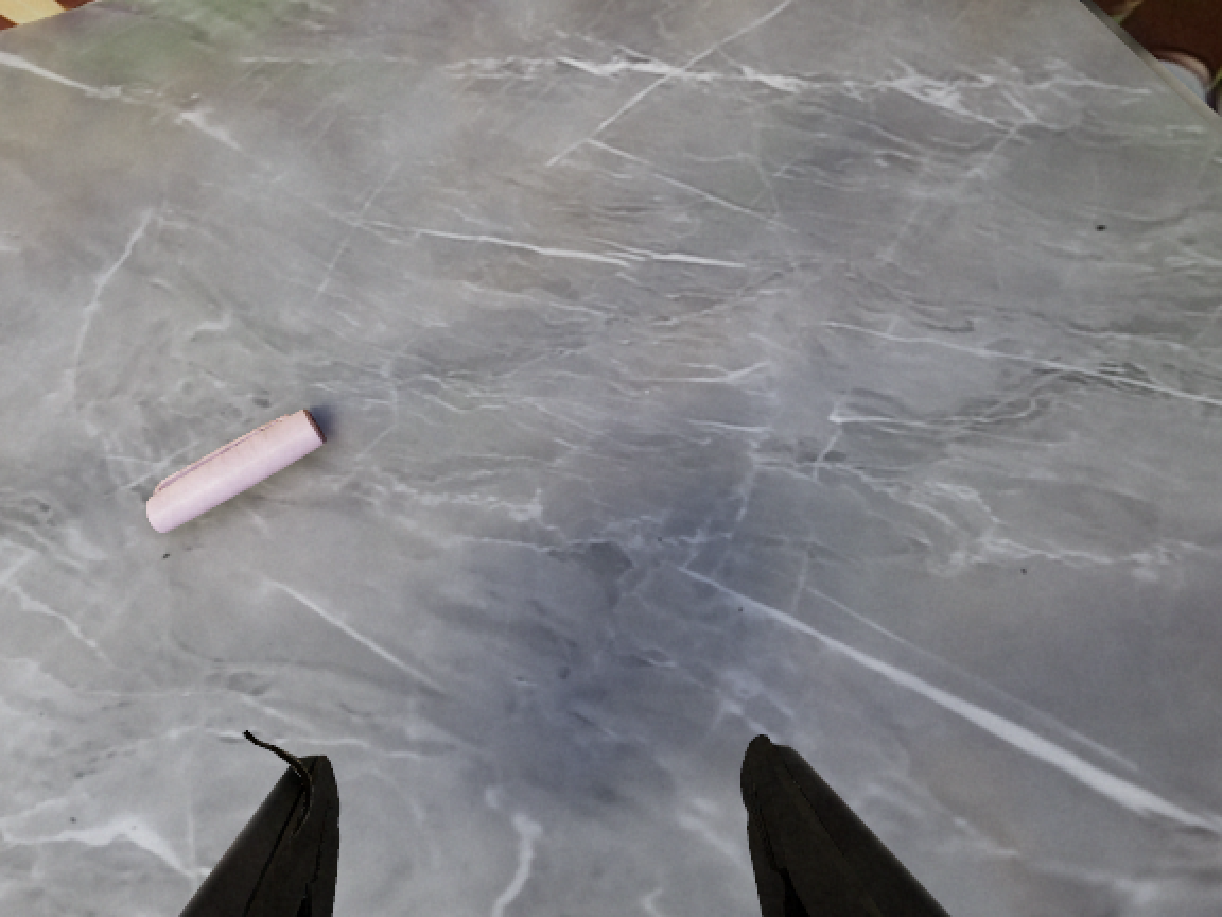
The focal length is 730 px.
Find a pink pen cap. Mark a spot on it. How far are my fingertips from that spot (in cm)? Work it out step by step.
Where the fingertips would meet: at (541, 799), depth ≈ 10.0 cm
Pink pen cap: at (187, 485), depth ≈ 23.1 cm
Forward = object depth - fingertip depth = 23.1 - 10.0 = 13.1 cm
Right of the fingertips ≈ -10.6 cm
Down from the fingertips ≈ -3.8 cm
Distance = sqrt(forward^2 + right^2 + down^2) = sqrt(13.1^2 + (-10.6)^2 + (-3.8)^2) = 17.3 cm
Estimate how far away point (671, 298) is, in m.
0.25
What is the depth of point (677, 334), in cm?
24.7
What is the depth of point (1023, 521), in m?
0.20
